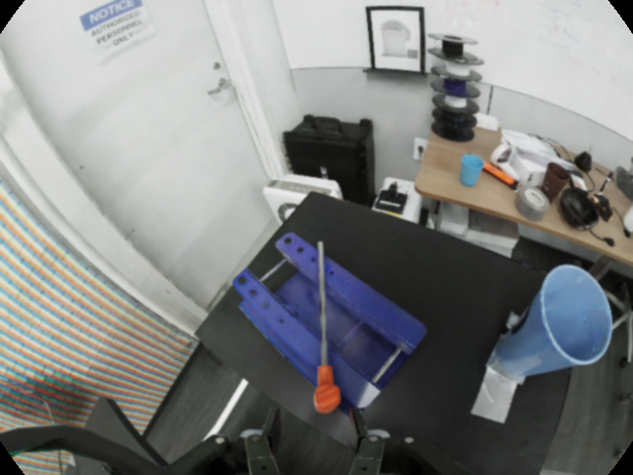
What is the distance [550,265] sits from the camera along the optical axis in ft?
3.835

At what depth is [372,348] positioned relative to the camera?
0.279 meters

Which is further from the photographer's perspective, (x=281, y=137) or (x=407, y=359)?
(x=281, y=137)

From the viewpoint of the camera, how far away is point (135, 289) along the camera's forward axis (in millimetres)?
565

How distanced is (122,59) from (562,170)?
5.217 feet

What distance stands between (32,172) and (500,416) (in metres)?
1.134

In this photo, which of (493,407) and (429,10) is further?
(429,10)

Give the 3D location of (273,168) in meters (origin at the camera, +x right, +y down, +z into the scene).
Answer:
(-0.263, -0.421, 1.535)

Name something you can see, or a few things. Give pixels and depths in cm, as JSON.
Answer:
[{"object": "black bowl", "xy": [578, 217], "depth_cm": 56.3}, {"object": "blue cup", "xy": [579, 335], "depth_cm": 14.5}, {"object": "filament spool", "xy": [463, 118], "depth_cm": 83.6}, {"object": "white plastic bag", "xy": [518, 139], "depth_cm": 72.6}]

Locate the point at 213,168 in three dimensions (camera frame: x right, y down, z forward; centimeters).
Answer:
(-53.1, -35.3, 122.9)

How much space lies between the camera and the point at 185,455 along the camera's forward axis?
0.260ft

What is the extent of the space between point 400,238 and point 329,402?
0.268 meters

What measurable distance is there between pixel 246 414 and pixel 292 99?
175.7 centimetres

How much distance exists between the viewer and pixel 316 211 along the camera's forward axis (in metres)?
0.437

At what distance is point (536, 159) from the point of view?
2.203 feet

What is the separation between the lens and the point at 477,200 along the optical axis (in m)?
0.697

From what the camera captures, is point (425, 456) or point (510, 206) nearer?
point (425, 456)

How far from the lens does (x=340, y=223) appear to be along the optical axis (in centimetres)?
41.1
